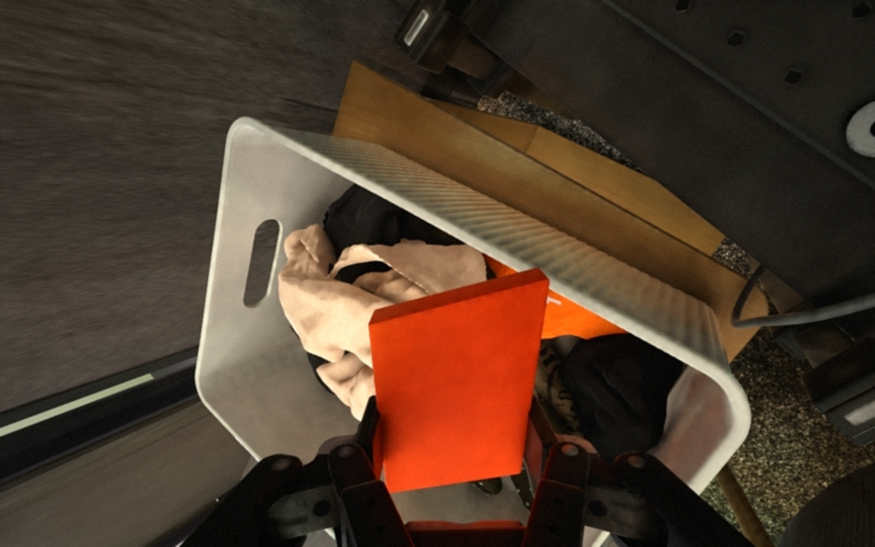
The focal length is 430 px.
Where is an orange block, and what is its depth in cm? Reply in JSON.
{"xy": [474, 430], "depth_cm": 16.4}
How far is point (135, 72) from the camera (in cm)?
46.7
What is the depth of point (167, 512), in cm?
163.6
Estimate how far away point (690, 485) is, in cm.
20.0
